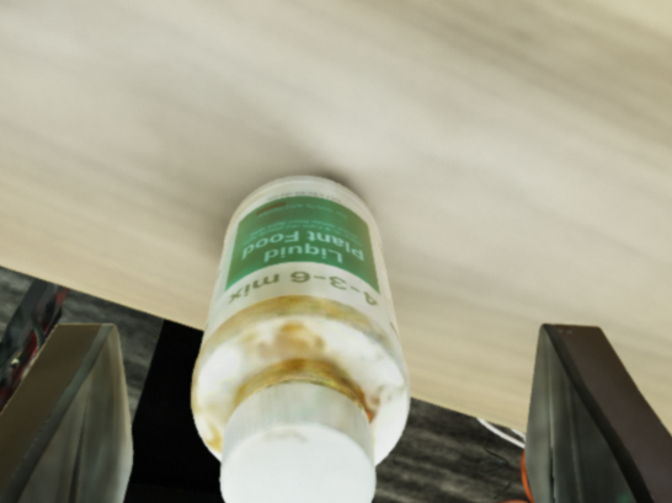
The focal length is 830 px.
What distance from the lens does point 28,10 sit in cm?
19.5

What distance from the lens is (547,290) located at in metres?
0.232

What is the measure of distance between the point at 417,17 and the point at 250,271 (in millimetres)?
77

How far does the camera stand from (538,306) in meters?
0.234

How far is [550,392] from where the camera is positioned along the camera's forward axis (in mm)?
93

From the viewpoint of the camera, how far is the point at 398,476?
1617 millimetres

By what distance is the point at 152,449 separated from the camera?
0.614 meters

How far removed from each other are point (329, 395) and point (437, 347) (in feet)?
0.338

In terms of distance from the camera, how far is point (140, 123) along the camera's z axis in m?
0.207

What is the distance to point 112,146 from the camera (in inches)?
8.26

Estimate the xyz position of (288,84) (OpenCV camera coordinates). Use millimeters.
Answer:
(-12, -41, 205)

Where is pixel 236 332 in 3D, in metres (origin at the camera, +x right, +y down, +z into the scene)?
(-0.018, 0.015, 0.149)

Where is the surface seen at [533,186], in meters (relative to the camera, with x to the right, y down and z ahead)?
(0.052, -0.017, 0.219)

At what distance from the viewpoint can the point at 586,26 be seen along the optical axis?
0.202m
